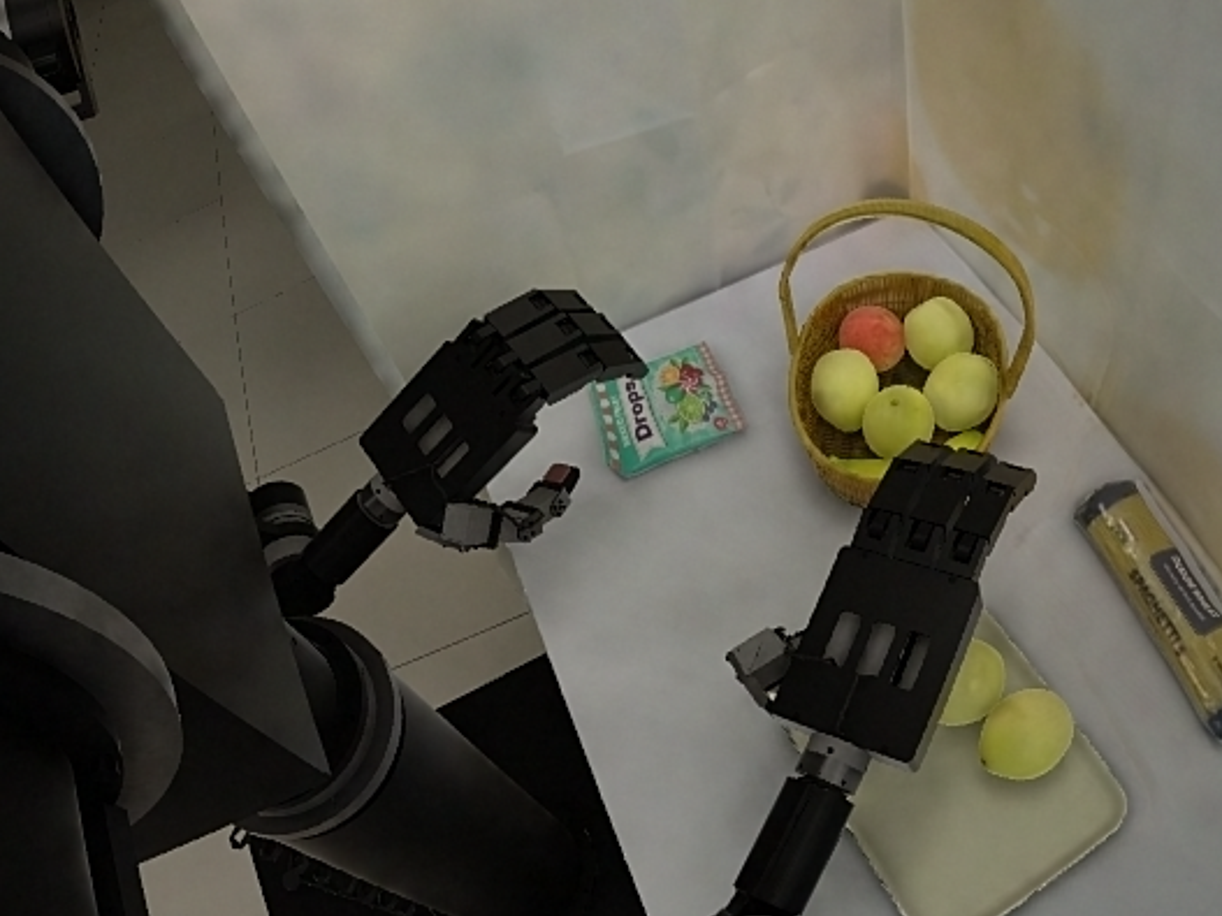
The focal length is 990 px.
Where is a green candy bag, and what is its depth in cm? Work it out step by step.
Pixel: (666, 425)
Endpoints: (600, 432), (727, 381)
Size in pixels = sqrt((727 - 600)^2 + (432 - 381)^2) = 137 px
Physical size: about 15.0 cm
Depth = focal length * physical size / size in pixels = 990 * 15.0 / 137 = 108.4 cm
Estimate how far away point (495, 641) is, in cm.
179.0
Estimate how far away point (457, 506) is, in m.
0.819
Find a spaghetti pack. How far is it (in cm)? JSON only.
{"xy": [1190, 636], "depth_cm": 70.6}
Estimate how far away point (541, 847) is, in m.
0.958
